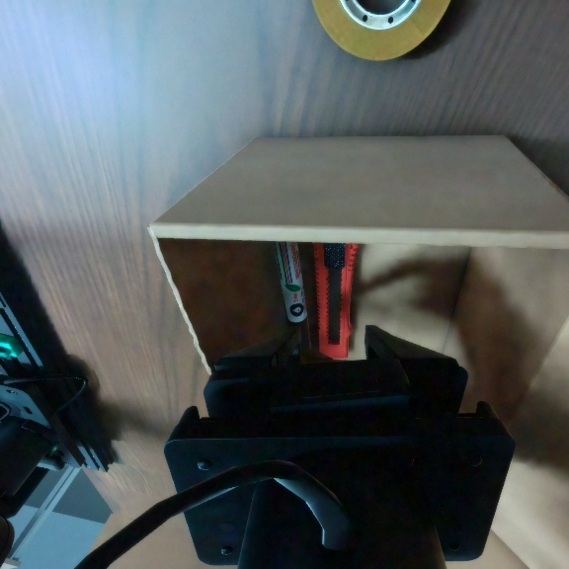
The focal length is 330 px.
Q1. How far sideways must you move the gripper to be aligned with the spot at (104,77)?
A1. Roughly 122 millimetres left.

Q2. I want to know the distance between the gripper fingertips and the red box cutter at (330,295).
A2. Approximately 40 millimetres.

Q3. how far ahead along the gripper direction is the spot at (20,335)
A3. About 91 millimetres along the axis.

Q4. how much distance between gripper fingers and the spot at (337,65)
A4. Estimated at 141 millimetres.

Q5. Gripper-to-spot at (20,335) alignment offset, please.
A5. Approximately 292 millimetres left and 61 millimetres down.

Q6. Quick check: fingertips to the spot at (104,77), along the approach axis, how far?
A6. Roughly 35 millimetres.

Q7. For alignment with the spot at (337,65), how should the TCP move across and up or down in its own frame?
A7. Move 1 millimetre right and 140 millimetres up.

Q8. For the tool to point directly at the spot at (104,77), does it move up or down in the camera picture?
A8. Needs to go up.

